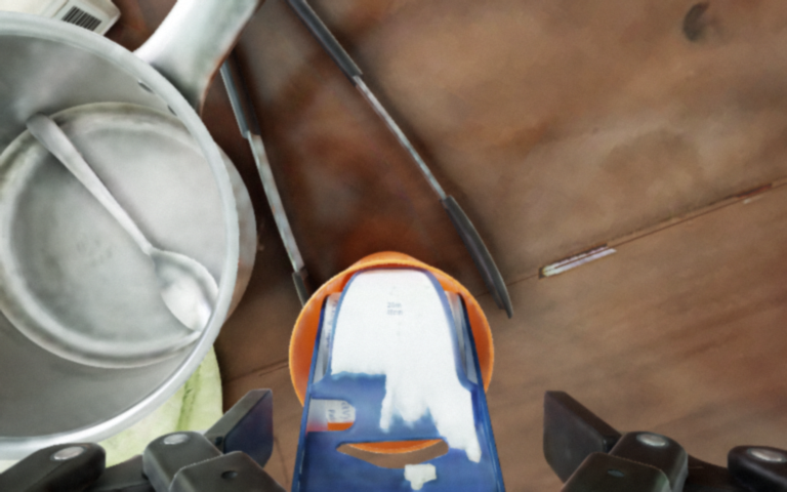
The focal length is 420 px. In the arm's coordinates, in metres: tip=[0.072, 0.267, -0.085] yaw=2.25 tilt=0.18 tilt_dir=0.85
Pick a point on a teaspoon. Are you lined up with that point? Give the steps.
Teaspoon: at (172, 279)
Where the gripper would land: (405, 395)
Offset right in the picture ~ -0.119 m
Offset up in the picture ~ 0.026 m
Picture right, in the arm's axes = (cos(yaw), sin(yaw)) = (cos(2.25), sin(2.25)) = (-0.628, 0.778)
Picture up, in the arm's axes = (-sin(yaw), cos(yaw)) = (-0.778, -0.628)
Move = offset right * picture right + offset up * picture up = -0.119 * (-0.628, 0.778) + 0.026 * (-0.778, -0.628) = (0.055, -0.109) m
Goal = tip + move = (0.072, 0.267) + (0.055, -0.109) = (0.127, 0.158) m
Distance to move = sqrt(0.055**2 + (-0.109)**2) = 0.122 m
Lined up (within 0.02 m)? 0.122 >= 0.02, so no
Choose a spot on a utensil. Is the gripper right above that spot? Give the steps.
Utensil: at (335, 48)
Where the gripper would land: (405, 395)
Offset right in the picture ~ -0.030 m
Offset up in the picture ~ 0.139 m
Picture right, in the arm's axes = (cos(yaw), sin(yaw)) = (cos(2.25), sin(2.25)) = (-0.628, 0.778)
Picture up, in the arm's axes = (-sin(yaw), cos(yaw)) = (-0.778, -0.628)
Move = offset right * picture right + offset up * picture up = -0.030 * (-0.628, 0.778) + 0.139 * (-0.778, -0.628) = (-0.089, -0.111) m
Goal = tip + move = (0.072, 0.267) + (-0.089, -0.111) = (-0.017, 0.156) m
Distance to move = sqrt((-0.089)**2 + (-0.111)**2) = 0.142 m
Lined up (within 0.02 m)? 0.142 >= 0.02, so no
